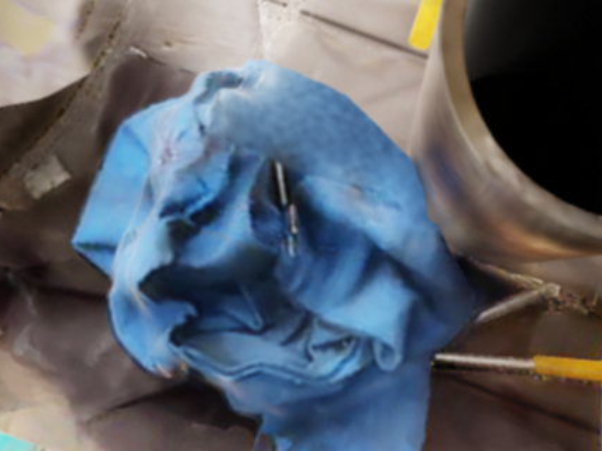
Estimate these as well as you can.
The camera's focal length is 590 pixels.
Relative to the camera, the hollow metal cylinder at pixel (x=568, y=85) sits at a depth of 0.256m.
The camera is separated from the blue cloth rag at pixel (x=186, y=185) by 0.207m.
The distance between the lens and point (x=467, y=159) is 0.138m.
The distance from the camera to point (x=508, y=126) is 0.262m.
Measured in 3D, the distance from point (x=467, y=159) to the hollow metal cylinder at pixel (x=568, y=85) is 0.150m.
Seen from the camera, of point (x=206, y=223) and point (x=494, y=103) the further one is point (x=494, y=103).
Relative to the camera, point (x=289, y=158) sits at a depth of 0.226m.
